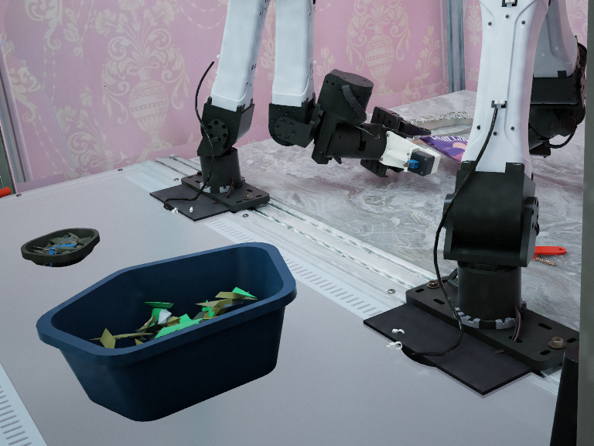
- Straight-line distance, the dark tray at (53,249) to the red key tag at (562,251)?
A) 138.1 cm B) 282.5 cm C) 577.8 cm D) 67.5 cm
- D
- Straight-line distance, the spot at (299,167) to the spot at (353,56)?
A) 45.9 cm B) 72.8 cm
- A
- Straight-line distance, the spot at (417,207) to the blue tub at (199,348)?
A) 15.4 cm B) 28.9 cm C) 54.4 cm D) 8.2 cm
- C
